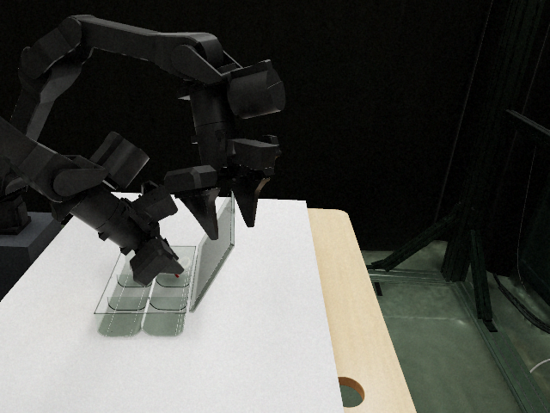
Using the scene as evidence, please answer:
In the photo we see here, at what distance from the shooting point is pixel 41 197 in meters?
2.186

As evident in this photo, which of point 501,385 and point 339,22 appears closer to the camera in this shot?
point 501,385

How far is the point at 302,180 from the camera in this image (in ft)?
6.690

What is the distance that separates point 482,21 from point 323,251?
1.409 meters

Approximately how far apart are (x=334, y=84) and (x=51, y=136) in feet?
4.162

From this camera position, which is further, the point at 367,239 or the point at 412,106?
the point at 367,239

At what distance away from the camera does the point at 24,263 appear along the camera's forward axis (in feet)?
2.787

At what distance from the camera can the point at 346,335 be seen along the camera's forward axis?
2.280ft

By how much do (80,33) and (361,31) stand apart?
53.43 inches

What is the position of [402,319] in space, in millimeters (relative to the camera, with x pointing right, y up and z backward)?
(483, -428, -1735)

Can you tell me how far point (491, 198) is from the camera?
83.02 inches

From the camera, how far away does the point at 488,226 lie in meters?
2.123

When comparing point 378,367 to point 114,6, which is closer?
point 378,367

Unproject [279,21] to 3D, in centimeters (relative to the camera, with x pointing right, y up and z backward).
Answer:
(1.8, 69.7, -172.4)

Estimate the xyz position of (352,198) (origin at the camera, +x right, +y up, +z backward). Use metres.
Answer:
(0.351, 0.037, -2.068)

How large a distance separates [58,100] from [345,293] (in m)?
1.715

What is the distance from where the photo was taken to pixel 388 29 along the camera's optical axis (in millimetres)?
1741

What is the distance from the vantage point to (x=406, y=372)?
1484mm

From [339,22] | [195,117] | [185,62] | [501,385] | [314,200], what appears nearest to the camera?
[185,62]

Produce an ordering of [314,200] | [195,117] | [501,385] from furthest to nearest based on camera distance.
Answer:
[314,200] → [501,385] → [195,117]

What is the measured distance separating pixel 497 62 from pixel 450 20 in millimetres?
276

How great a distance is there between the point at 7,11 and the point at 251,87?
5.771ft

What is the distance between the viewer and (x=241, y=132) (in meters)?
0.648
